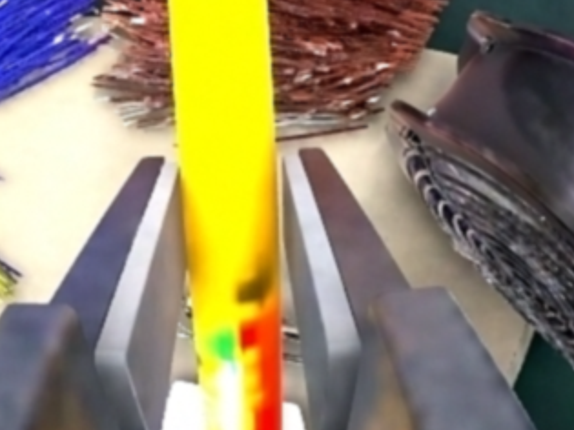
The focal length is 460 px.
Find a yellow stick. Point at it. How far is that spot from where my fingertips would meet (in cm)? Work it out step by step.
Where the fingertips would meet: at (234, 200), depth ≈ 8.4 cm
Yellow stick: at (237, 157), depth ≈ 7.1 cm
Forward = object depth − fingertip depth = 7.1 − 8.4 = -1.3 cm
Right of the fingertips ≈ 0.0 cm
Down from the fingertips ≈ -0.6 cm
Distance = √(forward² + right² + down²) = √((-1.3)² + 0.0² + (-0.6)²) = 1.4 cm
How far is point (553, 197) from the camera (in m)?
0.093
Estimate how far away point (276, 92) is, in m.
0.208
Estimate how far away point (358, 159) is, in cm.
22.2
